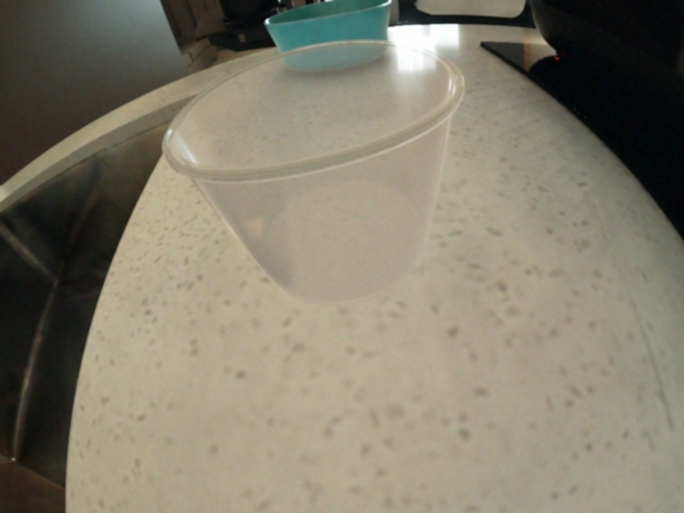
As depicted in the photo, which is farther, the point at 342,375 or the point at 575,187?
the point at 575,187

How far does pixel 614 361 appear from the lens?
70 millimetres

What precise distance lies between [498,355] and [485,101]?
0.159 m

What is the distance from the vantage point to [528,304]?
0.088 m

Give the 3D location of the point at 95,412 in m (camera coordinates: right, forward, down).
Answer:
(-0.096, 0.086, 0.061)

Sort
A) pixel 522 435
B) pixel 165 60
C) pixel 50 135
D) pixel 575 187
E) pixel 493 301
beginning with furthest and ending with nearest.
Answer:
pixel 165 60 → pixel 50 135 → pixel 575 187 → pixel 493 301 → pixel 522 435

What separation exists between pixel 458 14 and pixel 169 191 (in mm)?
454

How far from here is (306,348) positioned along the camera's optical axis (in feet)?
0.306

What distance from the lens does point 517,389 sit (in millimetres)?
74

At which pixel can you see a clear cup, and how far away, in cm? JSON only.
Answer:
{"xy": [297, 157], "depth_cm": 12.3}

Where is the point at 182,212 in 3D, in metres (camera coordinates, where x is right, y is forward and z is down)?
(-0.081, 0.146, -0.023)

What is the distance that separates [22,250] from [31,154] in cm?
29.4

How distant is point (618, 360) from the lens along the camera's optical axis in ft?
0.228

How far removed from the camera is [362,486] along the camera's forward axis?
0.066 metres

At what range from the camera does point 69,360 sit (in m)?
0.348

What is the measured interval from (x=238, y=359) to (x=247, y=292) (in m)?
0.025

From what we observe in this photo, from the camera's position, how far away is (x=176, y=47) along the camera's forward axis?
3.995 ft

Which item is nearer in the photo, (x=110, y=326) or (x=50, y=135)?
(x=110, y=326)
